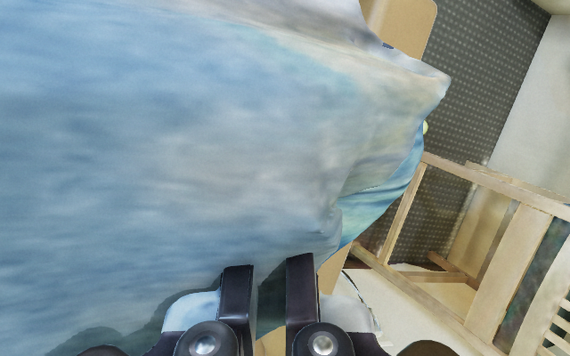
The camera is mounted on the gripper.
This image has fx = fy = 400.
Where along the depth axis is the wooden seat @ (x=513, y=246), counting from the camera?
About 110.6 centimetres.
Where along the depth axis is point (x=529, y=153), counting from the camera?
About 167.6 centimetres.
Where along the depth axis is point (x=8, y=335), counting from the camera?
About 8.9 centimetres.
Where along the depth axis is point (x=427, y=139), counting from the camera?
About 159.4 centimetres.
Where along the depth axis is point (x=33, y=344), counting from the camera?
About 9.3 centimetres.
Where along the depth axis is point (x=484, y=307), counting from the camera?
About 115.0 centimetres.
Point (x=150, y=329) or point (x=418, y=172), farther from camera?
Point (x=418, y=172).
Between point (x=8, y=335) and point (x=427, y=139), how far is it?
About 164.1 centimetres.
